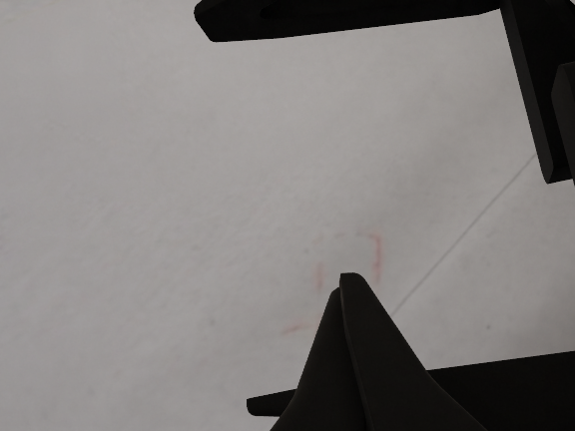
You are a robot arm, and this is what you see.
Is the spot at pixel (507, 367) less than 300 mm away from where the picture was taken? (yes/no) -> yes
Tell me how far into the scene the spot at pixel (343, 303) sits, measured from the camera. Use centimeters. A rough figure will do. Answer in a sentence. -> The z-distance from the camera to the spot at pixel (343, 303) is 10 cm.
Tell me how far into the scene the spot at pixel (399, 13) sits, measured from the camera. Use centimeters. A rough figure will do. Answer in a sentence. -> In camera coordinates, the spot at pixel (399, 13) has a depth of 20 cm.
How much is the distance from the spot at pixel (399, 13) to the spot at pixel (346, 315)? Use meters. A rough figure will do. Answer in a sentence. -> A string stretched from the spot at pixel (399, 13) to the spot at pixel (346, 315) would measure 0.12 m.
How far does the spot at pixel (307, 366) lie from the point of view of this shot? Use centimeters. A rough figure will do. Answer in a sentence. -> The spot at pixel (307, 366) is at a depth of 9 cm.
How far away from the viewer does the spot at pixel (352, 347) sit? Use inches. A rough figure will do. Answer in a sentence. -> In this image, the depth of the spot at pixel (352, 347) is roughly 4 in.
